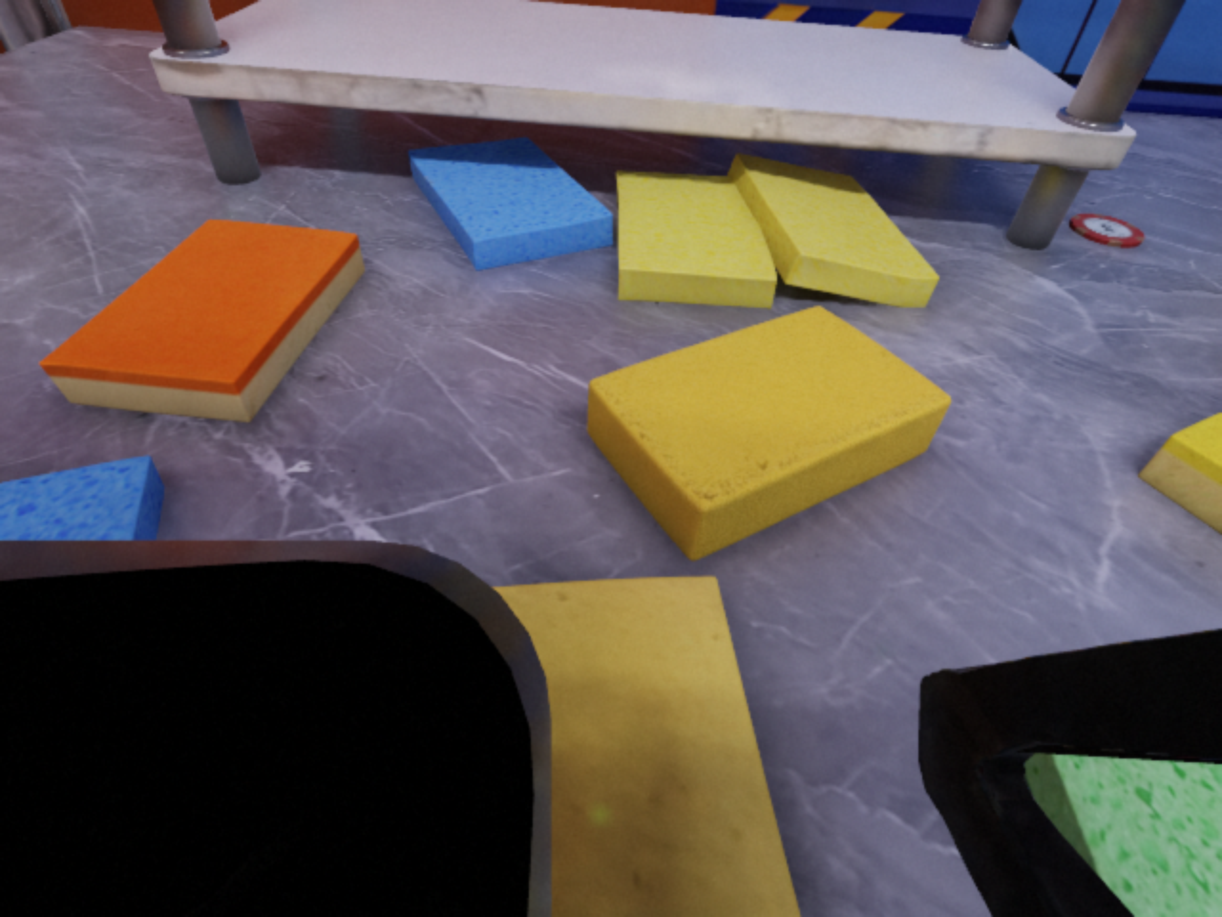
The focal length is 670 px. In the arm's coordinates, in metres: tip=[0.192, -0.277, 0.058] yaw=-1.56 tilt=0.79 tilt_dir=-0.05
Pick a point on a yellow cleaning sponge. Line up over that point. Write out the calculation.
Yellow cleaning sponge: pixel (800, 386)
Going straight down, the gripper lands at: (576, 854)
Gap right in the picture ≈ 0.072 m
Gap up in the picture ≈ 0.142 m
Picture right, in the arm's axes = (cos(yaw), sin(yaw)) = (cos(-1.56), sin(-1.56)) = (0.011, -1.000)
Picture up, in the arm's axes = (-sin(yaw), cos(yaw)) = (1.000, 0.011)
Move = gap right * picture right + gap up * picture up = 0.072 * (0.011, -1.000) + 0.142 * (1.000, 0.011) = (0.143, -0.070) m
Target = tip + move = (0.192, -0.277) + (0.143, -0.070) = (0.335, -0.347) m
Distance to move = sqrt(0.143^2 + (-0.070)^2) = 0.159 m
Lined up before moving (within 0.02 m)? 0.159 >= 0.02, so no
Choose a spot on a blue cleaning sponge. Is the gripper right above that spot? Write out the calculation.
Blue cleaning sponge: pixel (493, 230)
Going straight down, the gripper lands at: (576, 854)
Gap right in the picture ≈ -0.050 m
Gap up in the picture ≈ 0.270 m
Picture right, in the arm's axes = (cos(yaw), sin(yaw)) = (cos(-1.56), sin(-1.56)) = (0.011, -1.000)
Picture up, in the arm's axes = (-sin(yaw), cos(yaw)) = (1.000, 0.011)
Move = gap right * picture right + gap up * picture up = -0.050 * (0.011, -1.000) + 0.270 * (1.000, 0.011) = (0.269, 0.053) m
Target = tip + move = (0.192, -0.277) + (0.269, 0.053) = (0.461, -0.224) m
Distance to move = sqrt(0.269^2 + 0.053^2) = 0.274 m
Lined up (within 0.02 m)? 0.274 >= 0.02, so no
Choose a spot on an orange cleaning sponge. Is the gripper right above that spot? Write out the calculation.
Orange cleaning sponge: pixel (218, 358)
Going straight down, the gripper lands at: (576, 854)
Gap right in the picture ≈ -0.131 m
Gap up in the picture ≈ 0.153 m
Picture right, in the arm's axes = (cos(yaw), sin(yaw)) = (cos(-1.56), sin(-1.56)) = (0.011, -1.000)
Picture up, in the arm's axes = (-sin(yaw), cos(yaw)) = (1.000, 0.011)
Move = gap right * picture right + gap up * picture up = -0.131 * (0.011, -1.000) + 0.153 * (1.000, 0.011) = (0.152, 0.133) m
Target = tip + move = (0.192, -0.277) + (0.152, 0.133) = (0.344, -0.144) m
Distance to move = sqrt(0.152^2 + 0.133^2) = 0.202 m
Lined up (within 0.02 m)? 0.202 >= 0.02, so no
